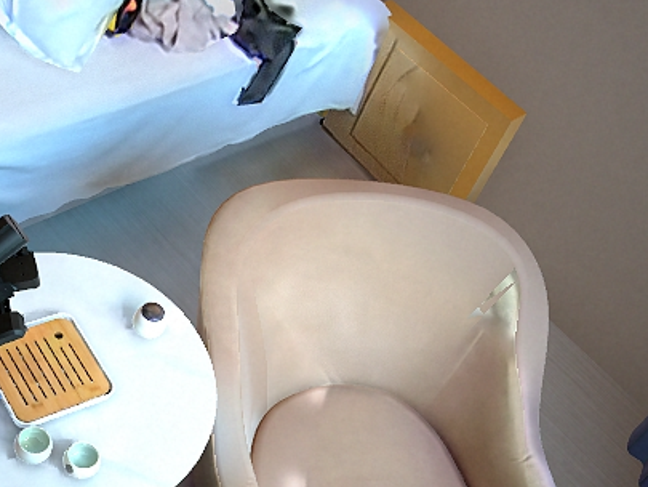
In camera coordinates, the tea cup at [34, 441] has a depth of 2.0 m.
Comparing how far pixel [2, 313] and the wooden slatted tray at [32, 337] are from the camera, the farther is the wooden slatted tray at [32, 337].
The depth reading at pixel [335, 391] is 2.7 m.
